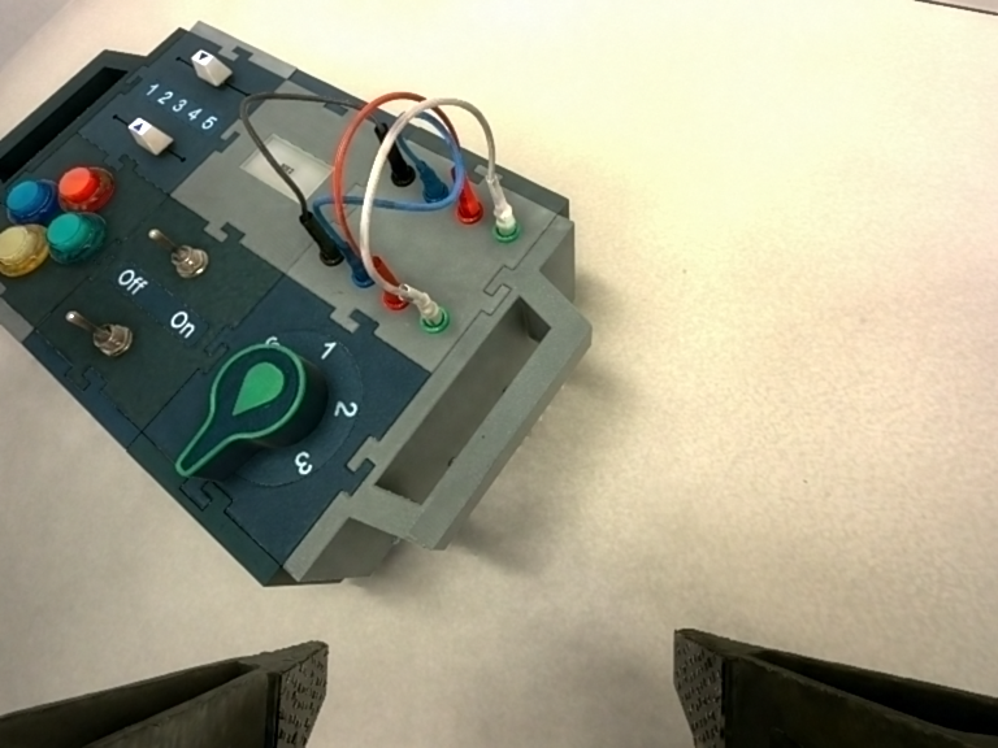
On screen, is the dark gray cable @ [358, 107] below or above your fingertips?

above

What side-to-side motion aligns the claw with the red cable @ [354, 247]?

57 mm left

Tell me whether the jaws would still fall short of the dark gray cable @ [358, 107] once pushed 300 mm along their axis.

no

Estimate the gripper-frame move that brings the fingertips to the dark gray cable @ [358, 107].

66 mm left, 184 mm up, 144 mm forward

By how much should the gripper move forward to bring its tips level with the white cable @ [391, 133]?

approximately 68 mm

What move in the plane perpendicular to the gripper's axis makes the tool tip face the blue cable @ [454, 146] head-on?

18 mm left, 150 mm up

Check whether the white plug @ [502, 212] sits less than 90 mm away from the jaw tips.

no

